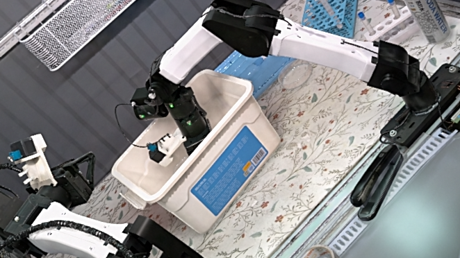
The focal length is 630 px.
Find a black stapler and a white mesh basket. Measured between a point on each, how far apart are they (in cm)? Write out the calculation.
Black stapler: at (364, 197), depth ≈ 109.4 cm
White mesh basket: at (90, 23), depth ≈ 153.5 cm
Gap in the image plane ≈ 69.7 cm
Depth gap = 153.5 - 109.4 = 44.1 cm
Total distance = sqrt(gap in the image plane^2 + depth gap^2) = sqrt(69.7^2 + 44.1^2) = 82.5 cm
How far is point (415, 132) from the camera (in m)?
1.184
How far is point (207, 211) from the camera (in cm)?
132.4
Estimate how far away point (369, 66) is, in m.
1.143
